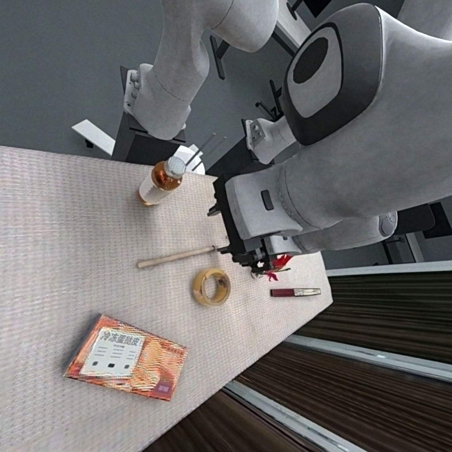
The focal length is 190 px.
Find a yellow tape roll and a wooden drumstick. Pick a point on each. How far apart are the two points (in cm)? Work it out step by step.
Yellow tape roll: at (219, 299), depth ≈ 50.7 cm
Wooden drumstick: at (161, 259), depth ≈ 45.9 cm
Offset in the image plane ≈ 18.4 cm
Depth offset = 50.7 - 45.9 = 4.8 cm
Distance = √(offset in the image plane² + depth offset²) = √(18.4² + 4.8²) = 19.0 cm
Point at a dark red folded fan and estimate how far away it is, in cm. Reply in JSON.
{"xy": [306, 292], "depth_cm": 79.4}
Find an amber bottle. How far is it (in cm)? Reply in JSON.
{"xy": [152, 193], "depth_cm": 42.3}
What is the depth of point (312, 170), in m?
0.166
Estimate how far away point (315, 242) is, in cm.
32.7
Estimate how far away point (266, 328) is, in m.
0.628
